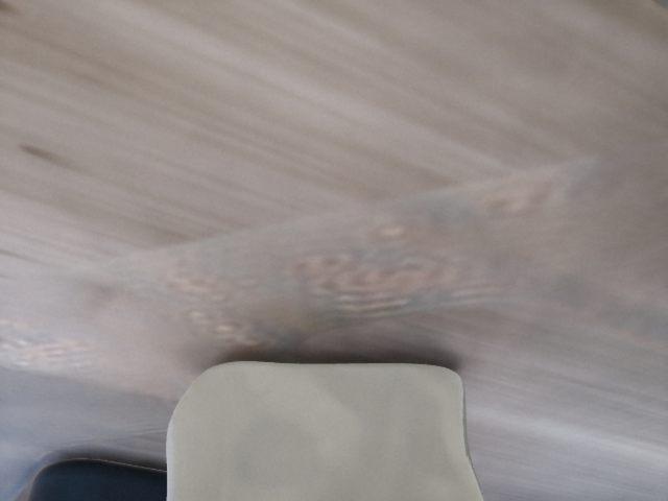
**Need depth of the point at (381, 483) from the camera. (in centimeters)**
13.8 cm.

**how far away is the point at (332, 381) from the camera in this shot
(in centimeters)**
15.0 cm.

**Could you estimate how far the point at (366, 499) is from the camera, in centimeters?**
13.6 cm.

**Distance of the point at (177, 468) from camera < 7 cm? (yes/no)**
No.

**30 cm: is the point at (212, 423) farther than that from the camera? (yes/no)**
No.

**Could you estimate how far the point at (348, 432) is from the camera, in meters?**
0.144 m.

